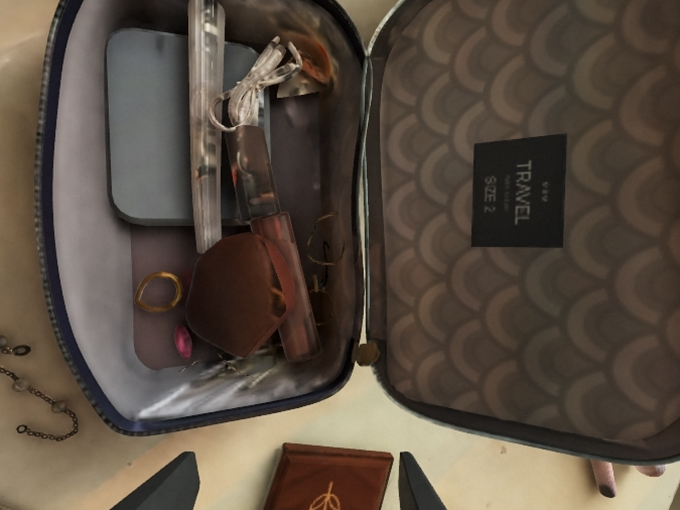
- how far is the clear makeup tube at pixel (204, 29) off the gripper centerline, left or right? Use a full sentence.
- The side-to-side move that centers the gripper on the clear makeup tube at pixel (204, 29) is 0.050 m left.
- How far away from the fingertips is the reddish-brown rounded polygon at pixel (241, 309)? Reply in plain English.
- Distance from the fingertips to the reddish-brown rounded polygon at pixel (241, 309): 0.070 m.
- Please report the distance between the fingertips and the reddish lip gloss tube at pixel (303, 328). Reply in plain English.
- Straight-line range from the fingertips to the reddish lip gloss tube at pixel (303, 328): 0.075 m.
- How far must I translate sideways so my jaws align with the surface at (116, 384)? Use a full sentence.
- Laterally, the surface at (116, 384) lies away from the gripper tips by 0.084 m left.
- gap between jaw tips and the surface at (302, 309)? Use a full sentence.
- Right now, the surface at (302, 309) is 0.079 m from the gripper tips.
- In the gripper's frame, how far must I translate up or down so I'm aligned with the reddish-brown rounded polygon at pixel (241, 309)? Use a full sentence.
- The gripper's vertical error to the reddish-brown rounded polygon at pixel (241, 309), expressed in its own frame, is 0.023 m up.
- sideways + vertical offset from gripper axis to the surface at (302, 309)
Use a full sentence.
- In the gripper frame, pointing the fingers straight at the surface at (302, 309) calls for a shift of 0.010 m left and 0.013 m up.
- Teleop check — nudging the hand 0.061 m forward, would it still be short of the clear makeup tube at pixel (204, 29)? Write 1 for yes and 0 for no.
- 1
